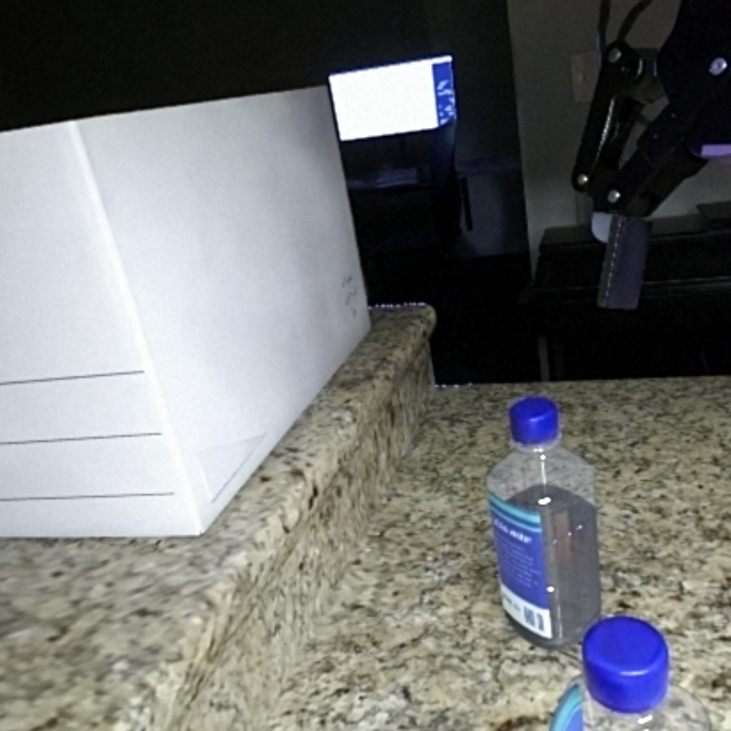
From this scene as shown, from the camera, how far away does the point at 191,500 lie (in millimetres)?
456

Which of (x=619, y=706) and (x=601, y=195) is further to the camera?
(x=601, y=195)

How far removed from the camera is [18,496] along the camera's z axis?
49.4 cm

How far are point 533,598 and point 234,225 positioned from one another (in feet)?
1.111

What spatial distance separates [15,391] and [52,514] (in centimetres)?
9.4

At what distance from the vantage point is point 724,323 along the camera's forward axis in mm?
1445

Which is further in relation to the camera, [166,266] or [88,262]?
[166,266]

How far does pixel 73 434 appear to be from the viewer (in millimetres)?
458

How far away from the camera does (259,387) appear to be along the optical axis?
21.46 inches

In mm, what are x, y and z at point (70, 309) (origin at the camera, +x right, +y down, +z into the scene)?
(-169, -31, 421)

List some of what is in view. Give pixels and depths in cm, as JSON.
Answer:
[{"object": "white cardboard storage box", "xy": [234, 309], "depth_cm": 51.4}]

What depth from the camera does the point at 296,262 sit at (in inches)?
24.22

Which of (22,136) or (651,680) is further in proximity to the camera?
(22,136)

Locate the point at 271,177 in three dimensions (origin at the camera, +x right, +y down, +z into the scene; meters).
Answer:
(-0.073, -0.151, 0.576)

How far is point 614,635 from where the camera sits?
231 millimetres

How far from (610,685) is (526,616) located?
0.234 metres

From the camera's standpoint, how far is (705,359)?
1.647 metres
